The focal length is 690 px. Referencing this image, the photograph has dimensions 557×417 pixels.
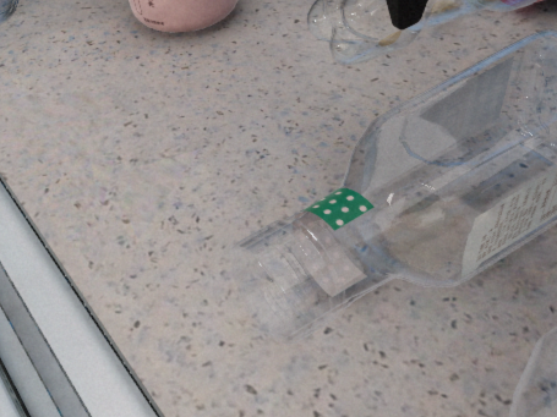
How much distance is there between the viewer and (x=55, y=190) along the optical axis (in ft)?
1.04

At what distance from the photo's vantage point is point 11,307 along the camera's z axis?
295 millimetres

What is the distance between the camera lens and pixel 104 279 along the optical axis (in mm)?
278

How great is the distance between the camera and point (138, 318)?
263 millimetres

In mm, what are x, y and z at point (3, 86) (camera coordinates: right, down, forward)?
(-157, -69, 382)

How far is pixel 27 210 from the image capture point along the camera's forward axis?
309mm

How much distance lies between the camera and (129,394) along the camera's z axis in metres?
0.25

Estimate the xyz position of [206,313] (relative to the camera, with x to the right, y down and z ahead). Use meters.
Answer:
(-0.029, 0.041, 0.264)

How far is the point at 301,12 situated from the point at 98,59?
123 millimetres

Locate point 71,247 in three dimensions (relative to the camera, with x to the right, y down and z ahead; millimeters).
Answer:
(-91, 17, 291)

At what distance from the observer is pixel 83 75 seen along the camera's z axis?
386 mm

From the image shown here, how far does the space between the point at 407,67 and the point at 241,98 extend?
88 mm

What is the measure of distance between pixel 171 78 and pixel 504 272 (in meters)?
0.20

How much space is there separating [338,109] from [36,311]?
17.6 cm

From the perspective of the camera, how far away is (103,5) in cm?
44.0

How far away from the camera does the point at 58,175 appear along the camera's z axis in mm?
325
